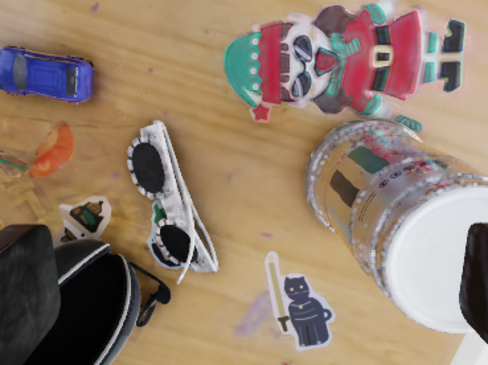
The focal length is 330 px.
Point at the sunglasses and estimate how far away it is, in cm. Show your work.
Location: (148, 175)
Edges: (140, 131), (195, 270)
Apparent size = √((195 - 140)² + (270 - 131)²) = 149 px
Physical size ≈ 11.3 cm
Depth = focal length × physical size / apparent size = 330 × 11.3 / 149 = 25.0 cm
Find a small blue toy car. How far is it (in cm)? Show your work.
Location: (29, 76)
Edges: (38, 94), (45, 54)
Apparent size = √((45 - 38)² + (94 - 54)²) = 41 px
Physical size ≈ 2.8 cm
Depth = focal length × physical size / apparent size = 330 × 2.8 / 41 = 22.5 cm
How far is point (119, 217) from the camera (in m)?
0.268
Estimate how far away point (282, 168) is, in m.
0.254
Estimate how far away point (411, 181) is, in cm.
14.1
